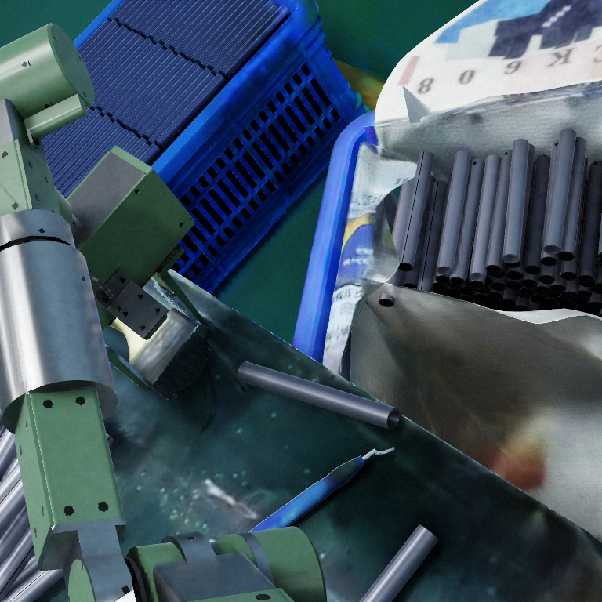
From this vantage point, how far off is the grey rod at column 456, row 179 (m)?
1.34
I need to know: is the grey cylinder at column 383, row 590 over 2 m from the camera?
nope
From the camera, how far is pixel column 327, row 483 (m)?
0.92
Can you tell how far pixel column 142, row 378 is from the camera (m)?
1.03
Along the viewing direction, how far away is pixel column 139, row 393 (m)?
1.06
